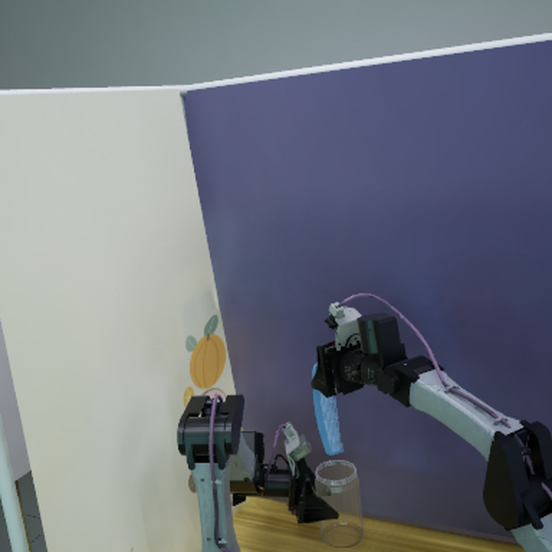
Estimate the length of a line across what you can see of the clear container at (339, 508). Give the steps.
True size ≈ 17.3 cm
Endpoints: (334, 460), (344, 547)
Size in the image = √((344 − 334)² + (547 − 460)²) = 88 px
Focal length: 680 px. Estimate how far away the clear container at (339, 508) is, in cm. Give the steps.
Depth = focal length × true size / size in the image = 680 × 17.3 / 88 = 133.7 cm
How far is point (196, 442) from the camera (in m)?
1.096
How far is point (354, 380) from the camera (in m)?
1.235
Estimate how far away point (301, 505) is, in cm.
134.0
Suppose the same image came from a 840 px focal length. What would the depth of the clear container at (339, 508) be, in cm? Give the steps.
Depth = focal length × true size / size in the image = 840 × 17.3 / 88 = 165.1 cm
